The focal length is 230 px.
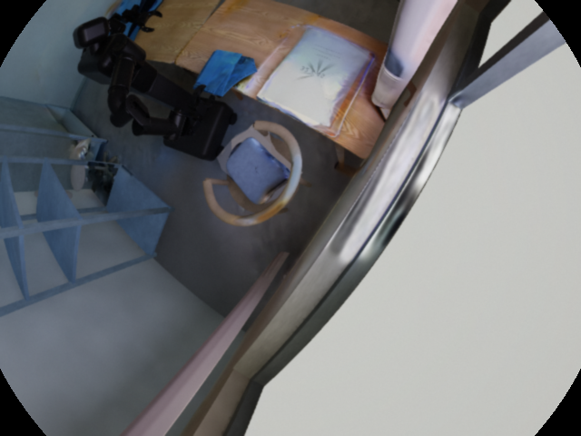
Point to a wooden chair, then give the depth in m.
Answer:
(273, 206), 0.929 m

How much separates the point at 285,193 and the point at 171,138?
1.772ft

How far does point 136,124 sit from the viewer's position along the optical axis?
64.3cm

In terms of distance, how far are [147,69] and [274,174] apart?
34.66 inches

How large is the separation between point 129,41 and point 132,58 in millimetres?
85

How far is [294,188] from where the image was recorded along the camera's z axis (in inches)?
36.26

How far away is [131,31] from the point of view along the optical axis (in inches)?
36.53

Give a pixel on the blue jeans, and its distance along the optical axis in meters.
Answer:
(237, 66), 0.875 meters

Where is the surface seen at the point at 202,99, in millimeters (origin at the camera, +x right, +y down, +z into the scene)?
(-659, -891, 1447)

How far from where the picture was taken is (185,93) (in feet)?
3.844

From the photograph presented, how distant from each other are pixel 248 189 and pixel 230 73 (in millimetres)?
597

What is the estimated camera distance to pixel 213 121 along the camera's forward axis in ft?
4.740

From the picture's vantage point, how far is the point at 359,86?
80.1cm

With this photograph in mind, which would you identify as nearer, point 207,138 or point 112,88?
point 112,88

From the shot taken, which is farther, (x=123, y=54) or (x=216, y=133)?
(x=216, y=133)

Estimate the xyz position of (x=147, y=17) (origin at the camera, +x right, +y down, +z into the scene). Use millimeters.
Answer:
(-807, -1130, 723)

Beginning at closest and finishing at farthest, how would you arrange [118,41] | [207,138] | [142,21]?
[118,41], [142,21], [207,138]

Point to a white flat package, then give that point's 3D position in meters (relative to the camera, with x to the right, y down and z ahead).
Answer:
[295,85], at (0.021, -0.554, 0.835)

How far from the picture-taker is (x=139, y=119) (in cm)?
58.1

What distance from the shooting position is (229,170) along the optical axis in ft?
3.794
